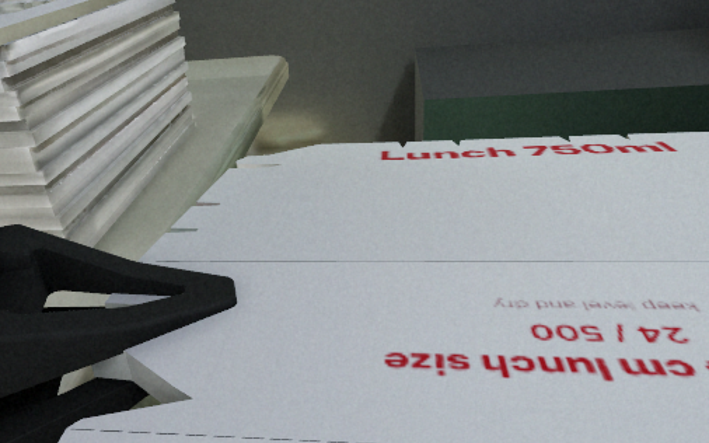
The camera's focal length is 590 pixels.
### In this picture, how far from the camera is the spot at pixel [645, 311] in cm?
about 16.7 centimeters

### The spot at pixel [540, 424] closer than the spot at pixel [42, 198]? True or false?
true

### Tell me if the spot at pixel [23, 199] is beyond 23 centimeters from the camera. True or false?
true

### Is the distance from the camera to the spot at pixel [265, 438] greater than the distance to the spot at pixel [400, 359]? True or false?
false

